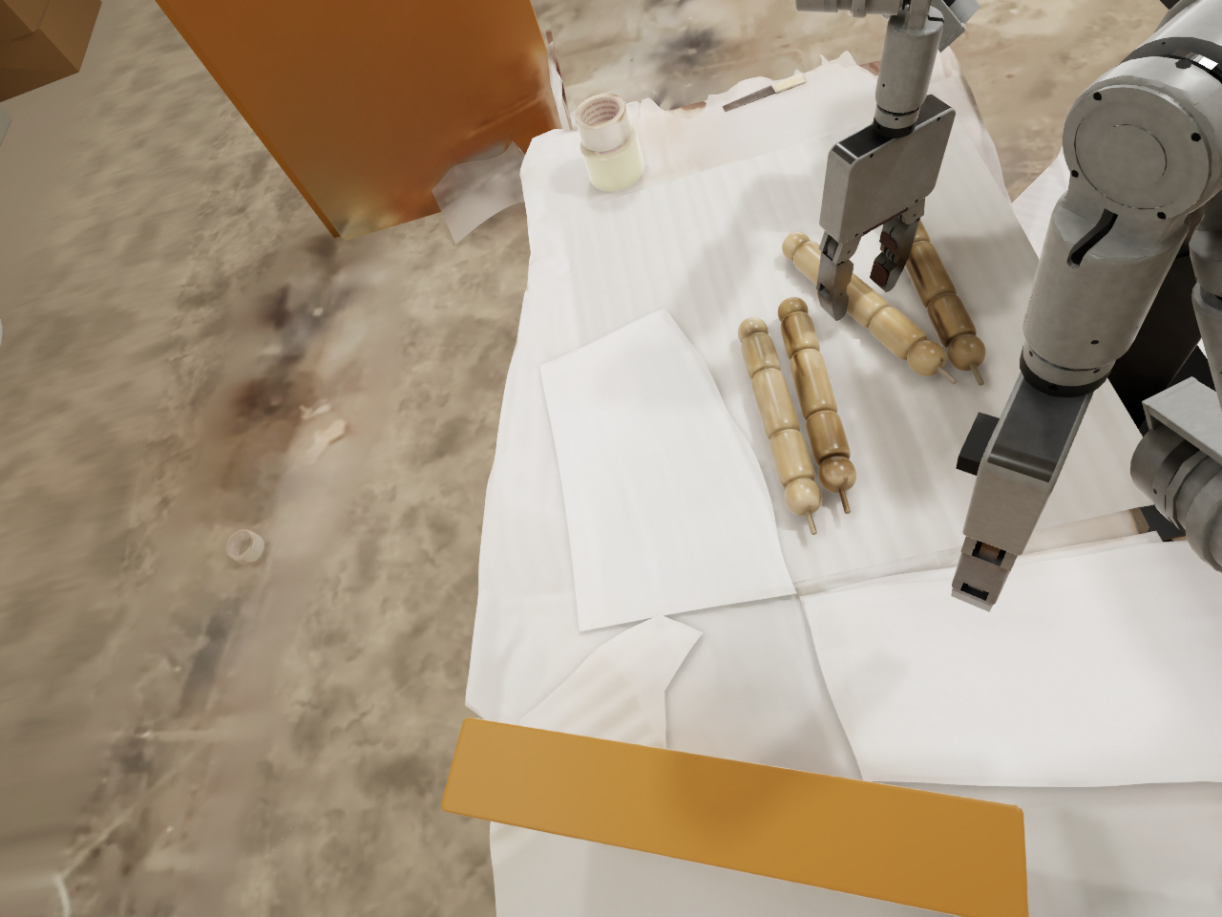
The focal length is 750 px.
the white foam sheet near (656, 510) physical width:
27.7cm
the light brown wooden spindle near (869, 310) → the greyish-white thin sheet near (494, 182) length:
163.6cm
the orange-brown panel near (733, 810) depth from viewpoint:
50.7cm
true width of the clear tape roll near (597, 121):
8.9cm
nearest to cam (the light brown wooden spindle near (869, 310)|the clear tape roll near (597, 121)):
The light brown wooden spindle
